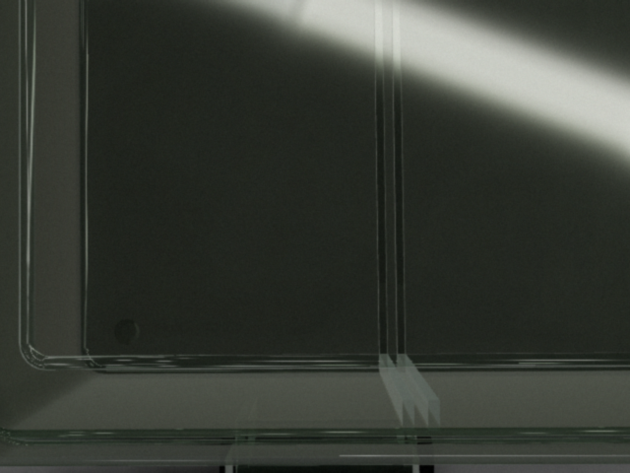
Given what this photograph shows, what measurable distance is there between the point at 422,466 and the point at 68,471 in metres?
0.062

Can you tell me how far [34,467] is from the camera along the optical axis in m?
0.138

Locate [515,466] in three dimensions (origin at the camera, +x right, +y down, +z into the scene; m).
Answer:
(0.031, 0.036, 0.137)

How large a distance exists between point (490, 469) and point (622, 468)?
0.020 meters

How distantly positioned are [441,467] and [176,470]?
4.2cm

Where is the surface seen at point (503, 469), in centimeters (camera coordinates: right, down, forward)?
(2.9, 3.6, 13.8)

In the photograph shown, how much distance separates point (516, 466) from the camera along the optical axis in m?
0.137

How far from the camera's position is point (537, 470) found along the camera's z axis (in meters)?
0.137

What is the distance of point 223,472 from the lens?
0.105 metres

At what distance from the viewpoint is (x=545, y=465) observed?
13.7 centimetres

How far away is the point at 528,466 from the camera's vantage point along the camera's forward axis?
0.137m

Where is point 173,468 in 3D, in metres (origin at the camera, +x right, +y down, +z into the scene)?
(-0.022, 0.036, 0.138)

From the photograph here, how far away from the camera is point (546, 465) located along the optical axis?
0.137 m

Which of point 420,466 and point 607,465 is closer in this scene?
point 420,466

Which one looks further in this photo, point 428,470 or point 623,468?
point 623,468

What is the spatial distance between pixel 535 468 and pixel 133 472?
0.063m

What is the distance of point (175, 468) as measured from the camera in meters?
0.138

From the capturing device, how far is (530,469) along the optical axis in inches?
5.41

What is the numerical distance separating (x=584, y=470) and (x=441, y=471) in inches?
0.87

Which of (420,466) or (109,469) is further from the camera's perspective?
(109,469)
